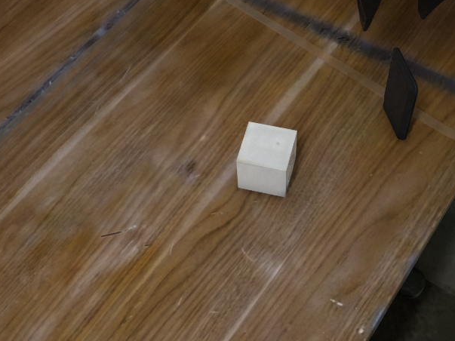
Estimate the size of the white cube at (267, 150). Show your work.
True size ≈ 7.3 cm
Endpoints: (259, 191), (272, 126)
Size in pixels = sqrt((272 - 259)^2 + (191 - 126)^2) = 66 px
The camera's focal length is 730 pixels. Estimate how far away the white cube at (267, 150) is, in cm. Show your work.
Depth = focal length * true size / size in pixels = 730 * 7.3 / 66 = 80.7 cm
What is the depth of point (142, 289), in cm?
73.2
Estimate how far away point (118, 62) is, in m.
0.920
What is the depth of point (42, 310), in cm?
72.3
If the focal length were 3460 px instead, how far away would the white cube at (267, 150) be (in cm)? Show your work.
Depth = focal length * true size / size in pixels = 3460 * 7.3 / 66 = 382.7 cm
